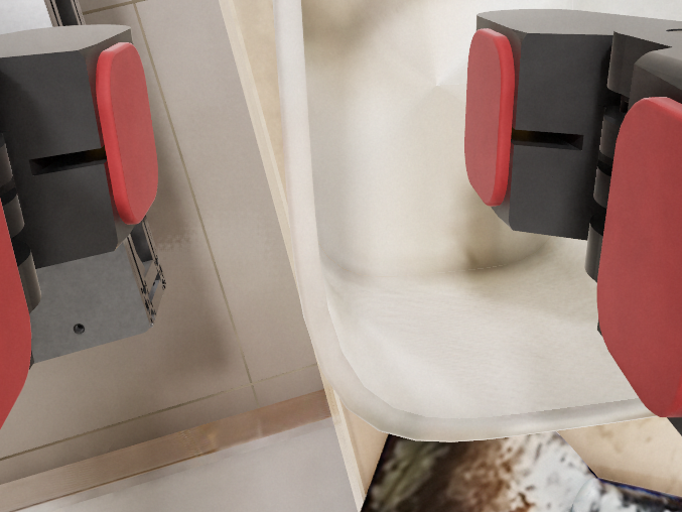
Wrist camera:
Let me check the distance from the point at (383,210) to the point at (112,85). I need it in inches. Tell me briefly. About 6.2 inches apart.
Taking 10 inches as the threshold, is the point at (112,85) beyond it from the camera? Write 1 for yes and 0 for no. 0
For my depth test, please say which of the point at (228,414) and the point at (383,210) is the farther object. Tell me briefly. Looks like the point at (228,414).
what depth is the point at (350,7) at
I need it in inches. Answer in a sentence. The depth is 10.1 inches.
What's the camera depth reading for the point at (596,187) in inches? Tell me briefly. Looks like 4.6 inches.
Is the point at (27,269) less than 3 inches away from where the picture was taken? Write 1 for yes and 0 for no. 0
What's the z-distance of the point at (57,428) from the camera in inches? Tell me briefly. About 41.9 inches.
